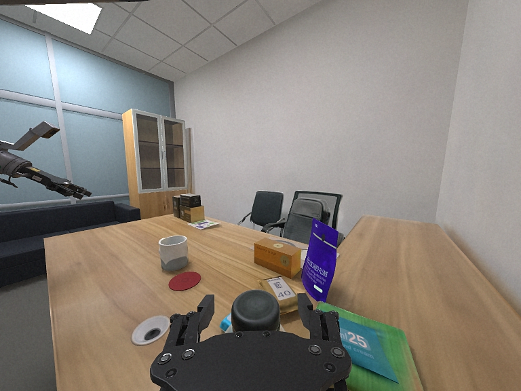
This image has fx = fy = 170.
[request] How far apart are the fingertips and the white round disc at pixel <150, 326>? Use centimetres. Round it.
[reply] The gap is 38 cm.
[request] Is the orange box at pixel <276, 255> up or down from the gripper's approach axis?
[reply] It's down in the gripper's frame.
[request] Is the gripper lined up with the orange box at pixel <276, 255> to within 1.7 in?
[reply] no
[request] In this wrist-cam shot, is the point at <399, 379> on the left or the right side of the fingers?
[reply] That's right.
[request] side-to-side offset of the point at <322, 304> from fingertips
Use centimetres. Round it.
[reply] 15 cm to the right, roughly.
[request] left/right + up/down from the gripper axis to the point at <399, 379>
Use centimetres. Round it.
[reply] Move the gripper 21 cm to the right and 17 cm down.
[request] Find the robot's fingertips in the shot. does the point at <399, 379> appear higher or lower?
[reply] The point at <399, 379> is lower in the shot.
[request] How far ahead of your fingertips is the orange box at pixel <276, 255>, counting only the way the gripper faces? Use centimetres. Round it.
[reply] 44 cm from the fingertips.
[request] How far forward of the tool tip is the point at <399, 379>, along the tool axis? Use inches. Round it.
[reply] Around 5 in forward.
